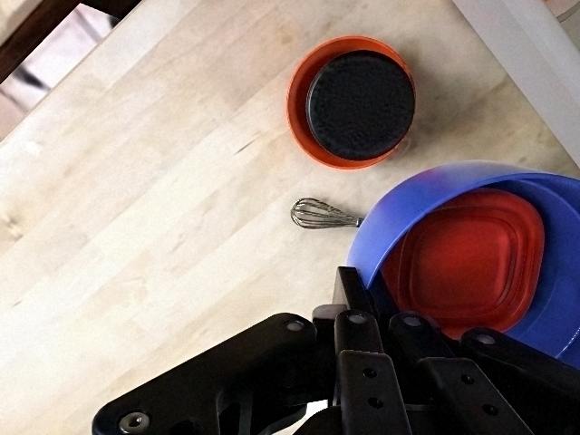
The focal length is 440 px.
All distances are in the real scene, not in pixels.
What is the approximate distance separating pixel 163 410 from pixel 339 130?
0.15m

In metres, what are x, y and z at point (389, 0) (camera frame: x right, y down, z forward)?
(0.064, -0.140, 0.284)

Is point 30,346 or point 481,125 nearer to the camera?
point 481,125

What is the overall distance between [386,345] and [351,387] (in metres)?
0.04

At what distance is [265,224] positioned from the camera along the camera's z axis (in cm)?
32.8

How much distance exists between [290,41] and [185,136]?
3.83 inches

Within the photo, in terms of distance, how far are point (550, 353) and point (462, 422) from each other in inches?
5.36

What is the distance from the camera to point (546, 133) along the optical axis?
1.001 ft

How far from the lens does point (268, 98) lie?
303 millimetres

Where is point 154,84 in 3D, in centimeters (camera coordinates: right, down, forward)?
(-9.3, -9.1, 30.2)

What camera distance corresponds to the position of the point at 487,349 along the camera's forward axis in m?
0.11

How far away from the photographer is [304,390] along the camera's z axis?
11.8cm

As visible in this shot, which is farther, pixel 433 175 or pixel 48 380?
pixel 48 380

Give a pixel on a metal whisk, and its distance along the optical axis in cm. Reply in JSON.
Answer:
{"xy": [356, 224], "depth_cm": 31.4}

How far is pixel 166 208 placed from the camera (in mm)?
326

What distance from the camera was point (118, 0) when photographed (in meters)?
0.51

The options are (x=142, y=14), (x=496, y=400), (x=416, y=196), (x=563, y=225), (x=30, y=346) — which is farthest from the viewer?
(x=30, y=346)

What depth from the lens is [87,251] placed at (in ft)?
1.10
